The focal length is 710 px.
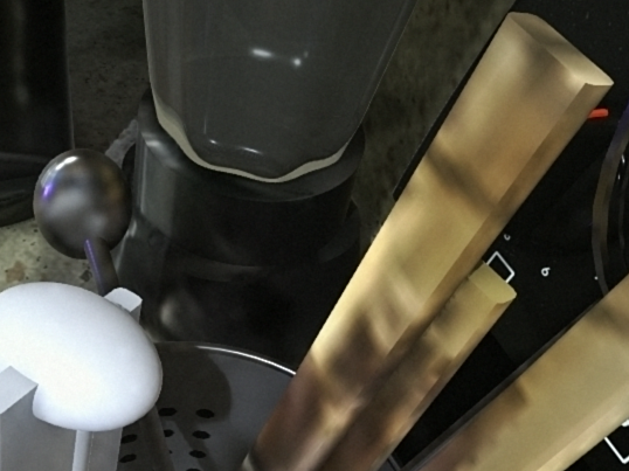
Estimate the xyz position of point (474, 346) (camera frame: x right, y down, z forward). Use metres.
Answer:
(0.033, 0.024, 0.152)

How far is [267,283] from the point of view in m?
0.42

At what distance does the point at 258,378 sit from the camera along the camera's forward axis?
0.680 feet

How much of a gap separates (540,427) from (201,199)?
262 millimetres

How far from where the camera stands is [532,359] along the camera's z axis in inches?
6.38

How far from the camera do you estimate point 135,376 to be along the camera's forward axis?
0.475 feet

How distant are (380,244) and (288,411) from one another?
6.1 cm

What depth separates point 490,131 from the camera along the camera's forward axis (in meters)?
0.12

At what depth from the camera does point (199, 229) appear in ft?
1.29

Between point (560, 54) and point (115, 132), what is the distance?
0.56 meters

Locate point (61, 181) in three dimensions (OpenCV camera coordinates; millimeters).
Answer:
(-58, -12, 158)

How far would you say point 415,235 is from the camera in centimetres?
14.1

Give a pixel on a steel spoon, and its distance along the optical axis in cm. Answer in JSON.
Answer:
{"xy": [96, 198], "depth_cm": 16.2}

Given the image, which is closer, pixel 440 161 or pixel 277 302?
pixel 440 161

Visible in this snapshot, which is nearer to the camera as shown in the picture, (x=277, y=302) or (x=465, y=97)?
(x=465, y=97)

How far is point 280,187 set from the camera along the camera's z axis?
1.264 ft

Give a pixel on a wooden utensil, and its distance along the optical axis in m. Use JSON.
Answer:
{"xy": [431, 214], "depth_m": 0.137}

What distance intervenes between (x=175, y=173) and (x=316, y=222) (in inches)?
3.32
